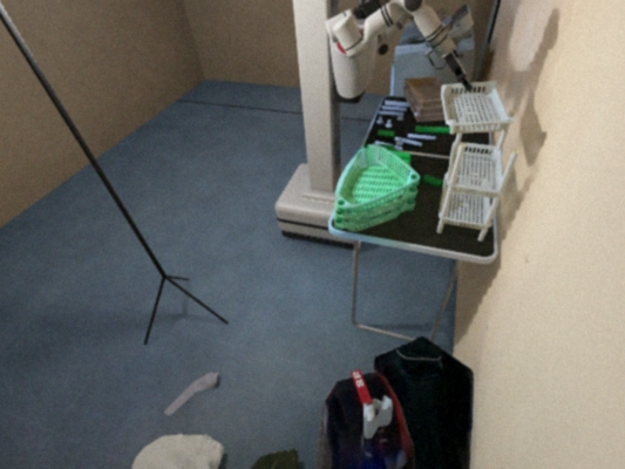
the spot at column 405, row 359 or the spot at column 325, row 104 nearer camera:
the spot at column 405, row 359
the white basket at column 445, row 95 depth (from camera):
1.1 m
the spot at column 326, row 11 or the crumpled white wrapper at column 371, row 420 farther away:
the spot at column 326, row 11
